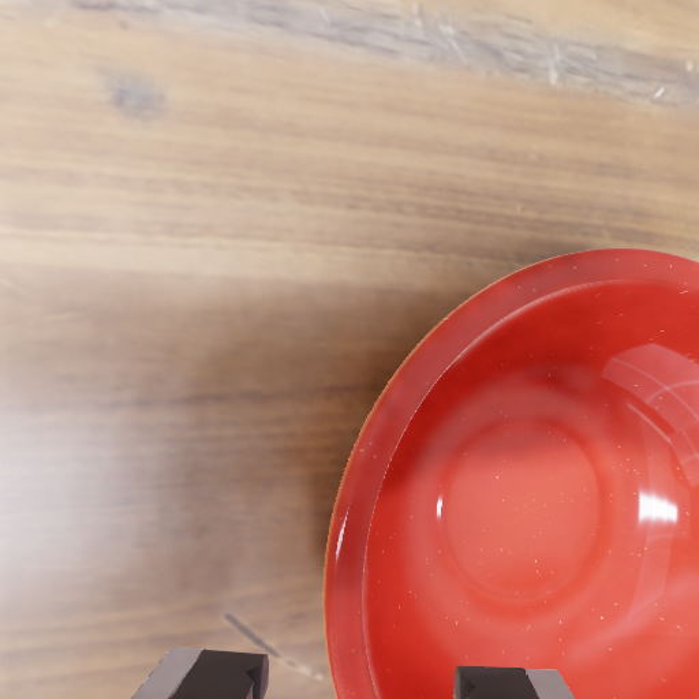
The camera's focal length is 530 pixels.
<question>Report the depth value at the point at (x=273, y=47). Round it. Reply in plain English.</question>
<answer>From the lens, the point at (x=273, y=47) is about 17 cm away.</answer>
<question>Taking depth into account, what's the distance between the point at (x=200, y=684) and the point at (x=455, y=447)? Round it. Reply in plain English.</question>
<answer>The distance from the point at (x=200, y=684) to the point at (x=455, y=447) is 12 cm.</answer>
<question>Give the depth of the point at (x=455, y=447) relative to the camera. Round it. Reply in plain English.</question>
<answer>The point at (x=455, y=447) lies at roughly 18 cm from the camera.</answer>
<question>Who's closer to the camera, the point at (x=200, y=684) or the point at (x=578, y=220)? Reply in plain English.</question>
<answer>Measured from the camera, the closer of the point at (x=200, y=684) and the point at (x=578, y=220) is the point at (x=200, y=684).</answer>
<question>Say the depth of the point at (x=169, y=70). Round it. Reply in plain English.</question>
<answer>As far as I can tell, the point at (x=169, y=70) is 16 cm from the camera.</answer>
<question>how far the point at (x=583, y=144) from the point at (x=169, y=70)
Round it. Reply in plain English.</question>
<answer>The distance of the point at (x=583, y=144) from the point at (x=169, y=70) is about 15 cm.</answer>
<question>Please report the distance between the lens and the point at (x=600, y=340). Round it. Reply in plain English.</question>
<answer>The point at (x=600, y=340) has a depth from the camera of 17 cm.</answer>
